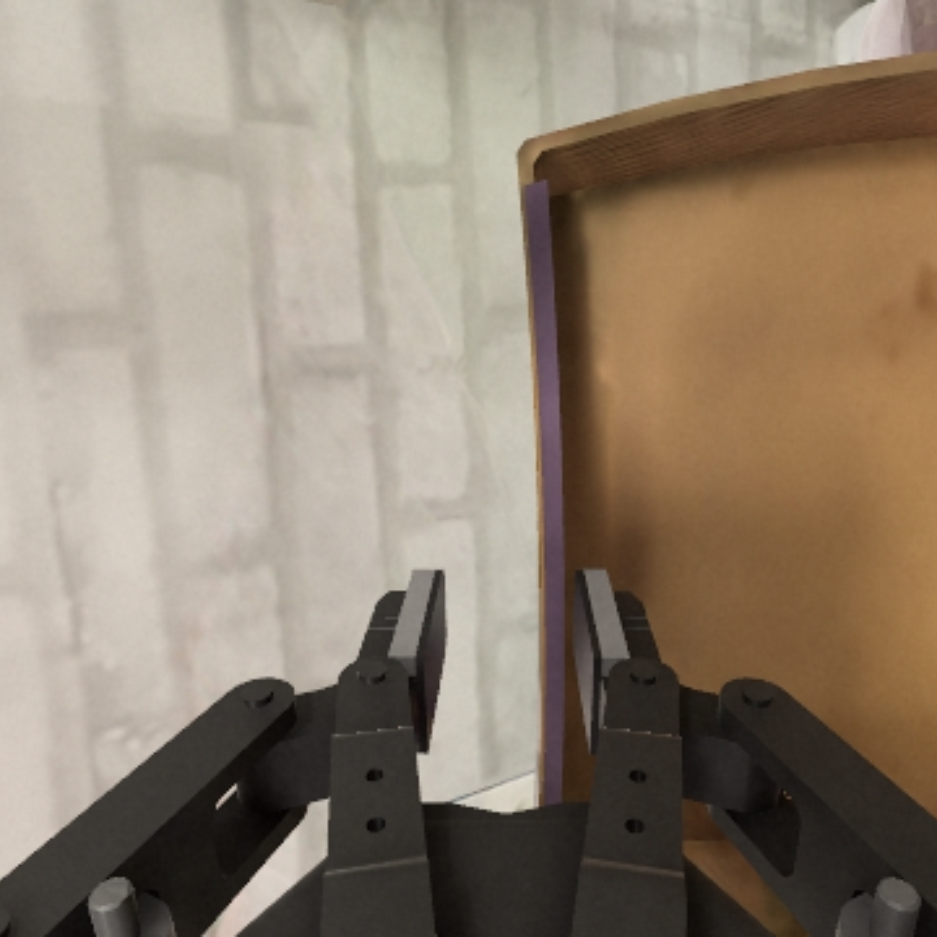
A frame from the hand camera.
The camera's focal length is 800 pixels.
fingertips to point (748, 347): Right 2.5 inches, up 1.9 inches, forward 2.2 inches.
